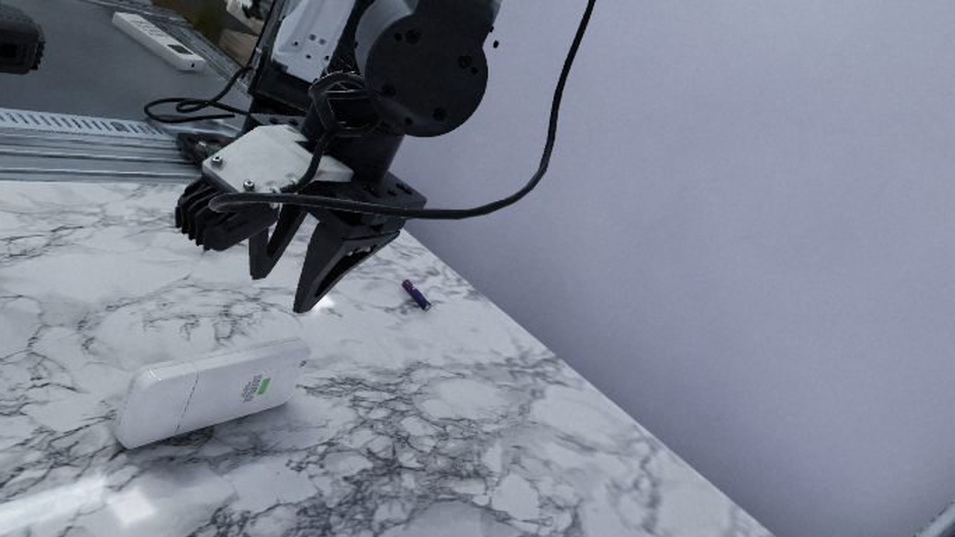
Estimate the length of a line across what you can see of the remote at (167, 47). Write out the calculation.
Actual span ≈ 14.0 cm
Edges: (115, 12), (201, 70)
Apparent span = sqrt((201 - 115)^2 + (70 - 12)^2) = 104 px
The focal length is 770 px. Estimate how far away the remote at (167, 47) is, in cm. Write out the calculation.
Depth = focal length * actual span / apparent span = 770 * 14.0 / 104 = 103.7 cm
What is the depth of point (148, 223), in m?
0.693
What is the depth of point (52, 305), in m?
0.541
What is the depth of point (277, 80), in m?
0.807
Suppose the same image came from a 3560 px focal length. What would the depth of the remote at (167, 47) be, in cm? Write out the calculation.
Depth = focal length * actual span / apparent span = 3560 * 14.0 / 104 = 479.2 cm
